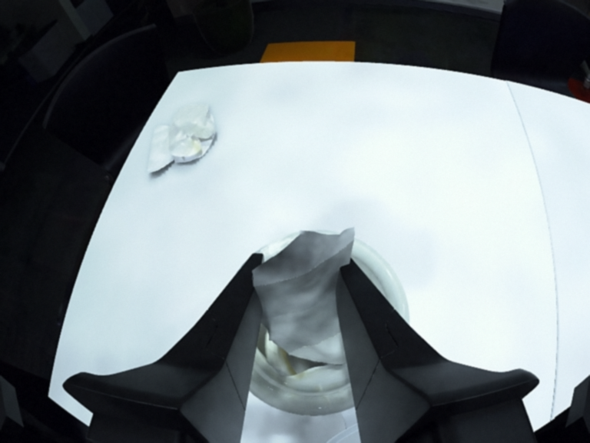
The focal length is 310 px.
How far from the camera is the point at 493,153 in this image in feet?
1.370

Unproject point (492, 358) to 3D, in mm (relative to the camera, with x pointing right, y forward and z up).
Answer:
(241, 294, -168)

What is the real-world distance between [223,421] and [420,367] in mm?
50

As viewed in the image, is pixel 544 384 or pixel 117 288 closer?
pixel 544 384

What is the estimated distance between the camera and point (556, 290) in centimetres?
30.7

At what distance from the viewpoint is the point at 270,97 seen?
1.794ft

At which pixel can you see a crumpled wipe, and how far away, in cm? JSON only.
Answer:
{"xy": [193, 124], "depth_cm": 51.9}

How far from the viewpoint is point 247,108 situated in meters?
0.543

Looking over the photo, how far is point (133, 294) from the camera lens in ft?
1.346

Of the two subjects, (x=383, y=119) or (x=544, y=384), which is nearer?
(x=544, y=384)

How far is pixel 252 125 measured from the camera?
1.702 feet

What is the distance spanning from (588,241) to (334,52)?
180.1 centimetres

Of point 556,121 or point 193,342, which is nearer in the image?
point 193,342

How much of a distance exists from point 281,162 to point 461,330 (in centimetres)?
35.1

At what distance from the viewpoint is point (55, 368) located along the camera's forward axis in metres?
0.369

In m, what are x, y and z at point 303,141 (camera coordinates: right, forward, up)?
(0.014, 0.482, 0.128)

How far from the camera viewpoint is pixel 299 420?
0.304 meters

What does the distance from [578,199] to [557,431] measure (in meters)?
0.514
